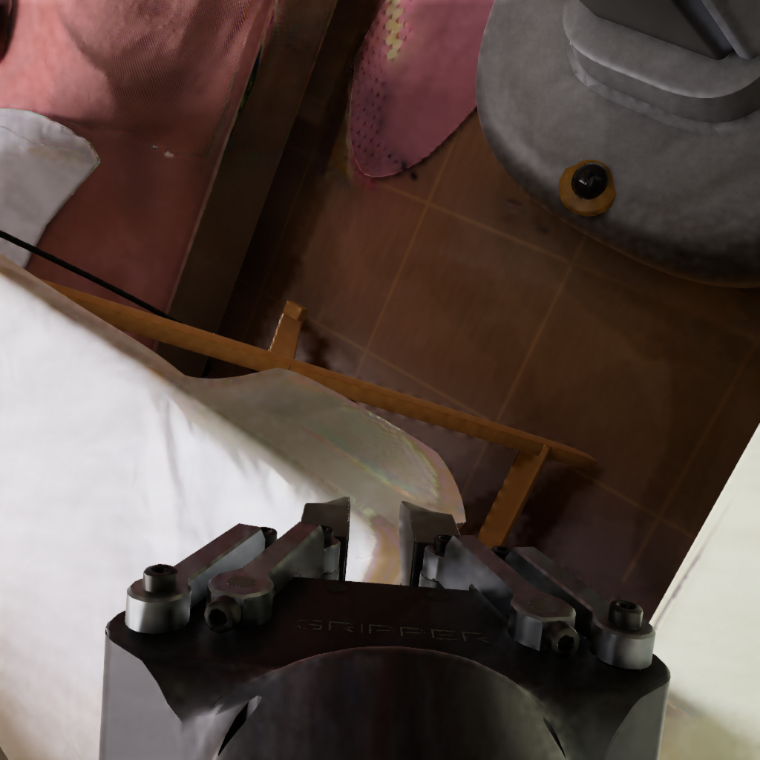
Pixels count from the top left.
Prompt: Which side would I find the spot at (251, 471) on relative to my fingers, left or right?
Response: I'd say left.

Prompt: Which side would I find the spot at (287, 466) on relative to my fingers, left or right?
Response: I'd say left.

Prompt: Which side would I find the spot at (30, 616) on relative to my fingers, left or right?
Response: I'd say left.

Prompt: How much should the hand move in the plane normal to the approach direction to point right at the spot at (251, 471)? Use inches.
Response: The gripper should go 2.8 inches left and 1.4 inches down.

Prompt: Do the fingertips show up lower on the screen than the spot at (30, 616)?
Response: Nope.

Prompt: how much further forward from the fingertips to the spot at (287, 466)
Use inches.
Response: Still 7.6 inches.

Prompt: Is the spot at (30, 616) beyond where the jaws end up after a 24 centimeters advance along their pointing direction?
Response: yep

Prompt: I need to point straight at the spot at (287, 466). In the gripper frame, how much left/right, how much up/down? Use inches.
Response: The alignment correction needed for the spot at (287, 466) in the tool frame is 1.9 inches left and 1.3 inches down.

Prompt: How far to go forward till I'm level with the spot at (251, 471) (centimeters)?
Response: Still 20.0 centimeters.

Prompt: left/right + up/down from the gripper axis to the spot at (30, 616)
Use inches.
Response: The sideways and vertical offset from the gripper's axis to the spot at (30, 616) is 10.3 inches left and 6.9 inches down.

